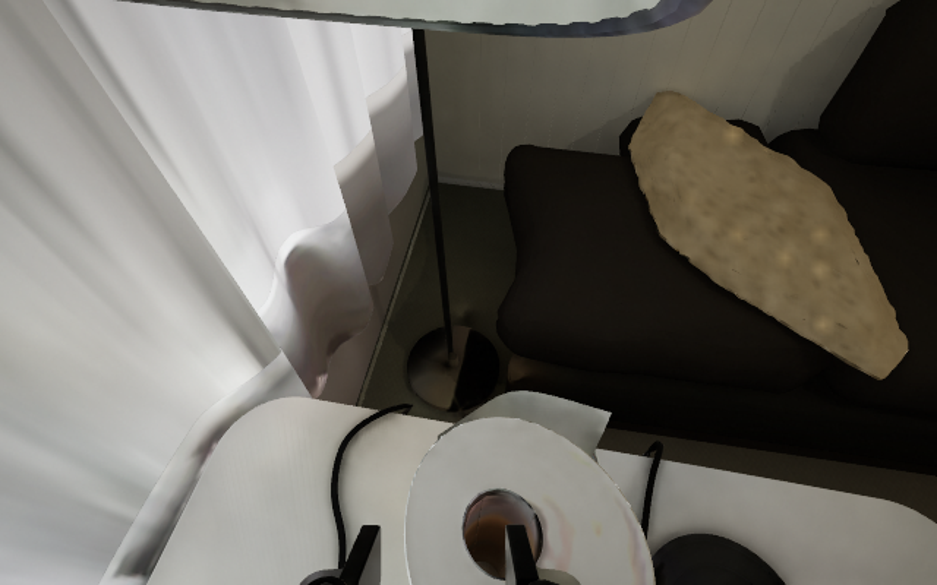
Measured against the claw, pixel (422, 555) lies left.
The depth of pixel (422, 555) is 22.9 centimeters.
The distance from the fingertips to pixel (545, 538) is 7.8 centimeters.
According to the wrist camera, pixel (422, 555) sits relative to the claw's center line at 3.2 centimeters down.
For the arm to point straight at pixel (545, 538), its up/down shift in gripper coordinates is 2.7 centimeters down.
